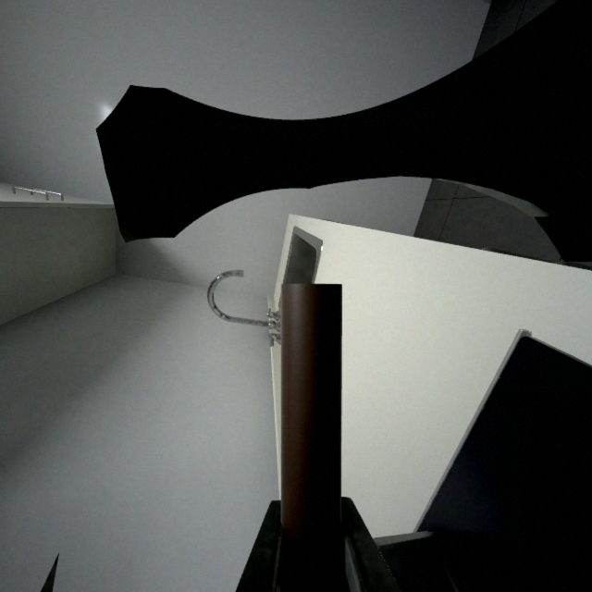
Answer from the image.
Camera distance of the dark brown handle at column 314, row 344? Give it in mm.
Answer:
67 mm.
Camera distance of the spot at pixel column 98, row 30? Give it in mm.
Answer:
1139 mm.
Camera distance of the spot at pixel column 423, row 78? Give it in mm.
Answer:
1352 mm.
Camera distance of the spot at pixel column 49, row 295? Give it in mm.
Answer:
1012 mm.
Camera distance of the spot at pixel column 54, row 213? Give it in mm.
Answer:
972 mm.
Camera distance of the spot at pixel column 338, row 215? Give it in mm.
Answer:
1525 mm.
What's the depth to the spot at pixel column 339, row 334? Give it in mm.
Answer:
71 mm.
